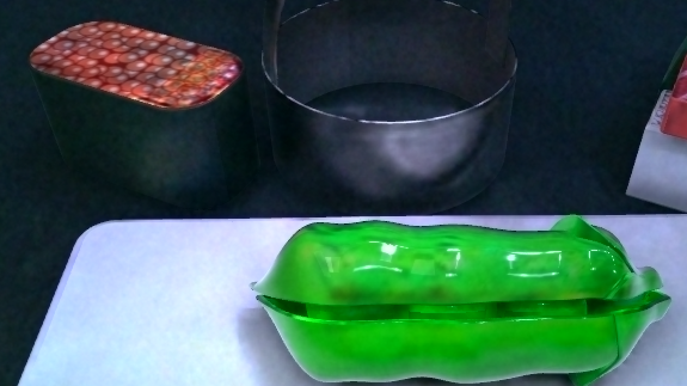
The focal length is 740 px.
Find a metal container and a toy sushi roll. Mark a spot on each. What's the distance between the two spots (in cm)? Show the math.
Metal container: pixel (343, 172), depth ~ 20.3 cm
Toy sushi roll: pixel (118, 127), depth ~ 20.3 cm
Difference in the image plane ~ 6.3 cm
Depth difference = 20.3 - 20.3 = 0.0 cm
Total distance = sqrt(difference in the image plane**2 + depth difference**2) = sqrt(6.3**2 + 0.0**2) = 6.3 cm
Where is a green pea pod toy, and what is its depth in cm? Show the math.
Location: (353, 349)
Opposite edges: (284, 343), (637, 339)
Span in the image = sqrt((637 - 284)**2 + (343 - 339)**2) = 353 px
Real span ~ 7.1 cm
Distance from the camera = focal length * real span / span in the image = 740 * 7.1 / 353 = 14.9 cm
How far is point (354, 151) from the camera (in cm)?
19.6
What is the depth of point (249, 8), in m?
0.306
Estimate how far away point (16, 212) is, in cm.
21.4
